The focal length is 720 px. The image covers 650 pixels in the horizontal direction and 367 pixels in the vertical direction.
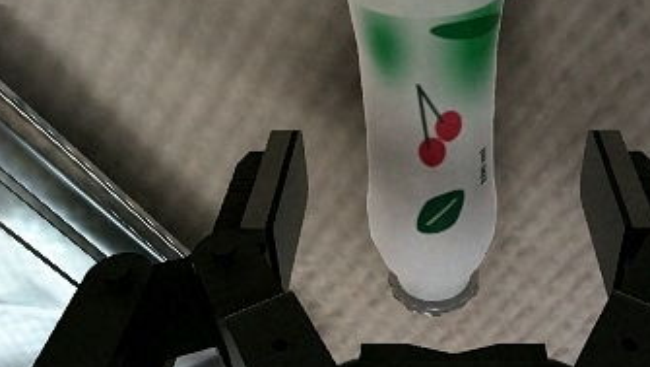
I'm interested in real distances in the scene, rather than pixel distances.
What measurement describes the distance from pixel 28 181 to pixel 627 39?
7.07 inches

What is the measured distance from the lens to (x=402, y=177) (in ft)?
0.577

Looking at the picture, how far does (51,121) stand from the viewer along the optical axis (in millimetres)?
219

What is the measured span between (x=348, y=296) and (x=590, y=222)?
4.15 inches

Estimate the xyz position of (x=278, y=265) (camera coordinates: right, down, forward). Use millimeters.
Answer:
(-9, 17, 154)

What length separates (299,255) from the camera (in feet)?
0.794

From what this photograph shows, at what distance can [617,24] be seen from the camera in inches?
7.03

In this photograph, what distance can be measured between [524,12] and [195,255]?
0.102 metres

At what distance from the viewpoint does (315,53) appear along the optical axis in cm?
19.5

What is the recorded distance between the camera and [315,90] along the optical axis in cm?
20.2

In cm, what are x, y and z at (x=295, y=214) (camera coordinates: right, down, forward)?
(-0.6, 0.7, 17.2)

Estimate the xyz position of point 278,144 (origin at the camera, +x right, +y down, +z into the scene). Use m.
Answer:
(-0.010, -0.009, 0.170)

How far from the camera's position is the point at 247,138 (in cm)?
21.6

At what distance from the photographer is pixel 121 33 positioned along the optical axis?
199mm

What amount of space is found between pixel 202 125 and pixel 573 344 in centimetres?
15.2

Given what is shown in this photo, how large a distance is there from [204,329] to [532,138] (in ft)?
0.356

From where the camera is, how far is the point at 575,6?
0.177 m
